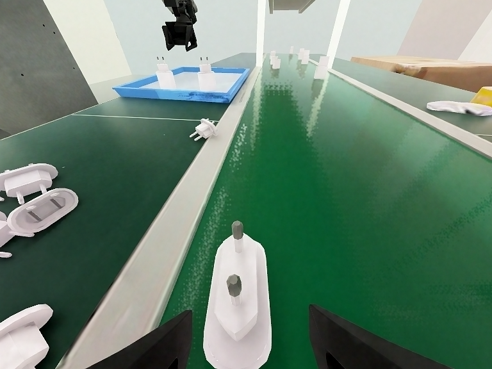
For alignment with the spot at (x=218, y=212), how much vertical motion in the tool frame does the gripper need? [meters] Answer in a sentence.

Nudge it 0.033 m up.

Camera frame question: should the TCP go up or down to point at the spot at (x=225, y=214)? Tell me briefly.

Up.

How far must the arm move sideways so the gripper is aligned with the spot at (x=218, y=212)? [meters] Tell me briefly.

About 0.030 m to the left, I think.

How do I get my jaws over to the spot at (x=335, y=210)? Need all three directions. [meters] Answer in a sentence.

It needs 0.090 m to the right, 0.034 m up and 0.100 m forward.

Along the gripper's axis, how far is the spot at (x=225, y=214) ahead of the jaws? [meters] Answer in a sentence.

I'd say 0.094 m.

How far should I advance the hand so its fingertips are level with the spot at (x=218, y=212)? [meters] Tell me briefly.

Still 0.096 m.

